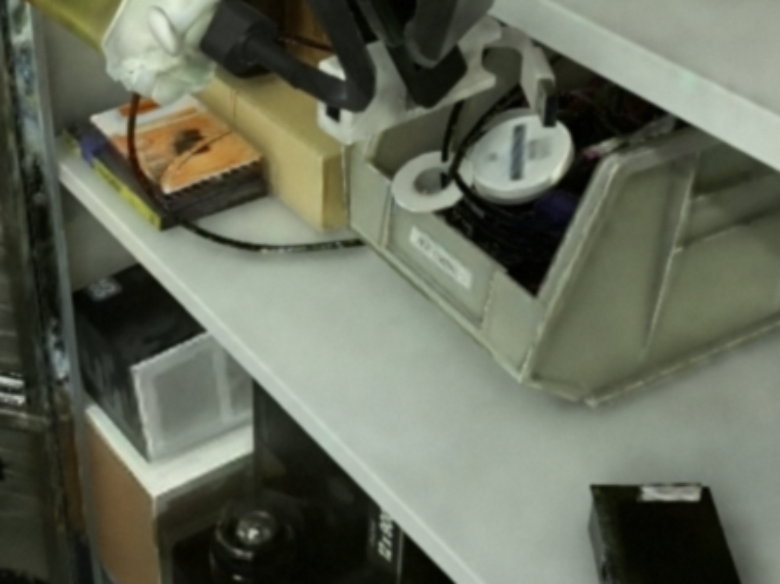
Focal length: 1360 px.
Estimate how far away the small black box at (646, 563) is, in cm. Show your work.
True size ≈ 6.8 cm
Endpoints: (595, 565), (734, 562)
Apparent size = √((734 - 595)² + (565 - 562)²) = 139 px
Depth = focal length × true size / apparent size = 1360 × 6.8 / 139 = 66.5 cm
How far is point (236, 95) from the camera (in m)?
1.00
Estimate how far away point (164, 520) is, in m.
1.10
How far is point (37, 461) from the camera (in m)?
1.16
